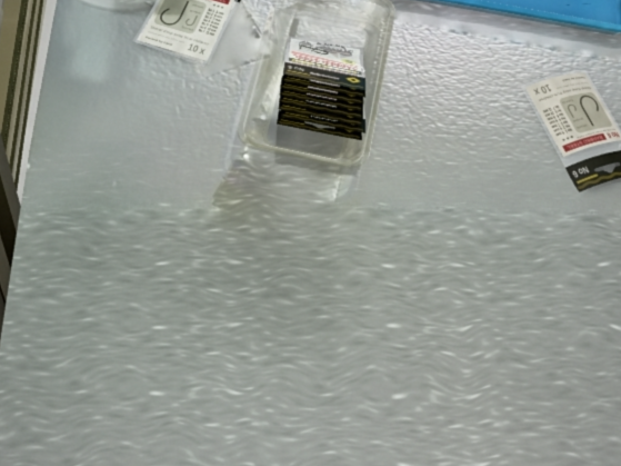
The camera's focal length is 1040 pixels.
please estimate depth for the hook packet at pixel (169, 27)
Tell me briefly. 93.0 centimeters from the camera.
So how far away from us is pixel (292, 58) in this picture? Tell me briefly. I'd estimate 88.3 centimeters.
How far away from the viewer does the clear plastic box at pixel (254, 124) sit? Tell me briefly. 87.9 centimeters, roughly.
